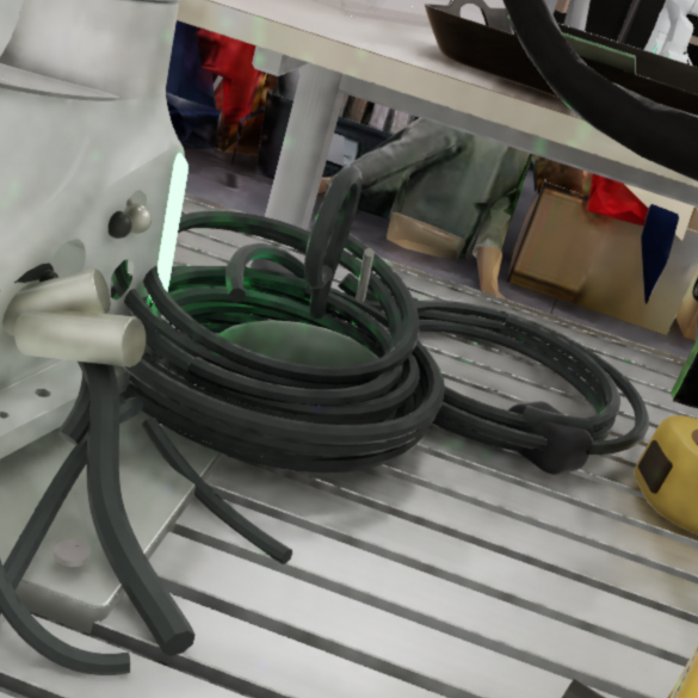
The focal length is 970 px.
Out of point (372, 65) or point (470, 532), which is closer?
point (470, 532)

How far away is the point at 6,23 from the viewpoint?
1.109 ft

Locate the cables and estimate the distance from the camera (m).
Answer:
(335,204), 0.362 m

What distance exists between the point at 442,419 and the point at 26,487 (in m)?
0.204

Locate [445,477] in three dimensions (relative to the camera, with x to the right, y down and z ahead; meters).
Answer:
(0.042, 0.056, 0.421)

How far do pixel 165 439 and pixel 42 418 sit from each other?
48 mm

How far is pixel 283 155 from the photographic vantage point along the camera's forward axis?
3.025 feet

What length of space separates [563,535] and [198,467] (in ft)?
0.520

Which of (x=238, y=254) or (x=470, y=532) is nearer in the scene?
(x=470, y=532)

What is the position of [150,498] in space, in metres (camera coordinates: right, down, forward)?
(-0.070, 0.053, 0.338)

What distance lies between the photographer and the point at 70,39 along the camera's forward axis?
0.348 meters

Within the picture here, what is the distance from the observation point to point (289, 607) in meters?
0.314

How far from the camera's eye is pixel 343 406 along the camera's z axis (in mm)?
390

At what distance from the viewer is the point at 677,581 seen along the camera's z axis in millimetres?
395

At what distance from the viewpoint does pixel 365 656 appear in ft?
1.001

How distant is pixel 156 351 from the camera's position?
391 millimetres

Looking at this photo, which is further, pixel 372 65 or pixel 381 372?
pixel 372 65

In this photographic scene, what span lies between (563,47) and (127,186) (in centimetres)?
17.5
